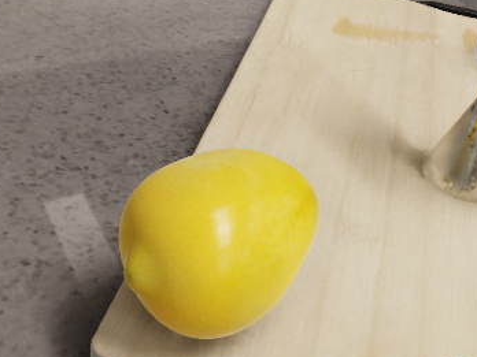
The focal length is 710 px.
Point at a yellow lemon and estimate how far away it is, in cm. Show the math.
Position in the image: (214, 226)
Edges: (167, 327), (255, 150)
Apparent span = sqrt((255 - 167)^2 + (327 - 150)^2) = 198 px
Real span: about 7.1 cm
Distance = focal length * real span / apparent span = 710 * 7.1 / 198 = 25.5 cm
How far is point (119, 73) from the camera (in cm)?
44.7
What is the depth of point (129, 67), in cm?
45.4
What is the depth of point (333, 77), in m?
0.434
